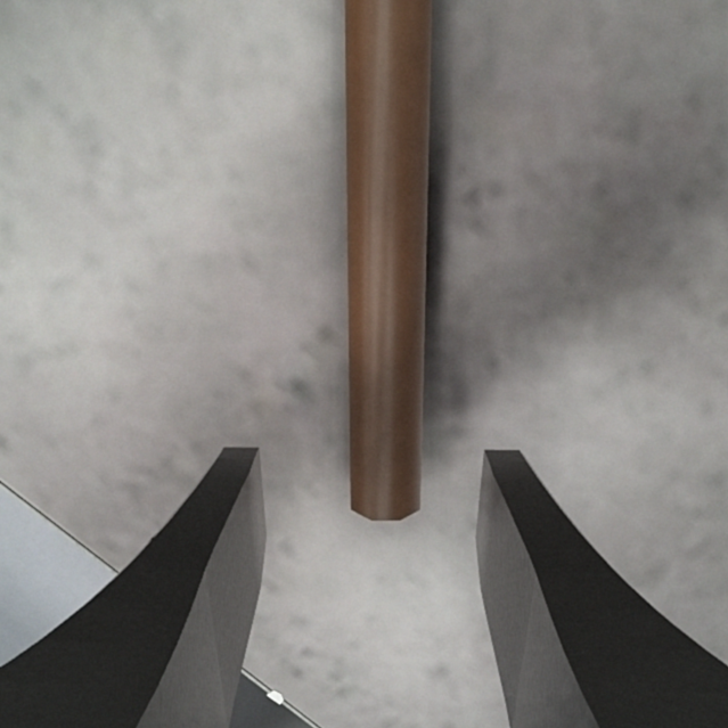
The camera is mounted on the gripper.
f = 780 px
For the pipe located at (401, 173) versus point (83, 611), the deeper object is the pipe located at (401, 173).
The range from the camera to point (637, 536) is 7 in.
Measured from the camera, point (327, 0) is 5 in away.
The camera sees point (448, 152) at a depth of 6 in.
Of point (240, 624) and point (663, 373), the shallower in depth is point (240, 624).
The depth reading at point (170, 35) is 5 in.
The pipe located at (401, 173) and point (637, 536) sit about 4 in from each other.
